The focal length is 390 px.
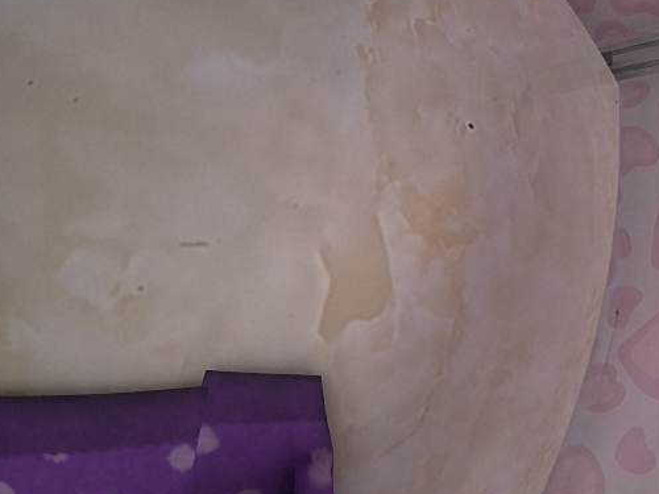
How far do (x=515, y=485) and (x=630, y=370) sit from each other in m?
0.135

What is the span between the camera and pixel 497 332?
6.51 inches

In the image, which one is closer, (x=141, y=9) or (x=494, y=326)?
(x=141, y=9)

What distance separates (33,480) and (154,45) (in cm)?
12.4

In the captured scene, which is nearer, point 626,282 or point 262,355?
point 262,355

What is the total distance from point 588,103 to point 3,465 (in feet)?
1.181

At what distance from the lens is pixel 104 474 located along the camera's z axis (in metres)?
0.079

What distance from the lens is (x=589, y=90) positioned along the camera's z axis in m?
0.231

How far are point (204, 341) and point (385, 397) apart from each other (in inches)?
2.73

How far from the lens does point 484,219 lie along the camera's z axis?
158 millimetres

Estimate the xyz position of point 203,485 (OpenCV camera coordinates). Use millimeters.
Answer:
(-36, 69, 93)

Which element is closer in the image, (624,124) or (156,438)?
(156,438)

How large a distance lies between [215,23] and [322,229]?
7.2cm

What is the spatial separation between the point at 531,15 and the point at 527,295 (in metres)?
0.173

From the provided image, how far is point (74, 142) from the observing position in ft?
0.268

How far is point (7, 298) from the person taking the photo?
0.073 m

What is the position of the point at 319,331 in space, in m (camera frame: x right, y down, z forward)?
(-0.003, 0.026, 0.118)

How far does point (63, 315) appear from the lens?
81 millimetres

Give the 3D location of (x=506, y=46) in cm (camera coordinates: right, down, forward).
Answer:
(9.4, -10.6, 17.2)

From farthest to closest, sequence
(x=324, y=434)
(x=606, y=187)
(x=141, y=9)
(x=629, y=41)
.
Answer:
1. (x=629, y=41)
2. (x=606, y=187)
3. (x=324, y=434)
4. (x=141, y=9)

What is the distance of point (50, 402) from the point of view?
0.074 meters

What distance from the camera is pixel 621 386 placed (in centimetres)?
22.8

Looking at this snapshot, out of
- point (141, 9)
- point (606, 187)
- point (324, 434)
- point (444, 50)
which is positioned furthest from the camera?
point (606, 187)
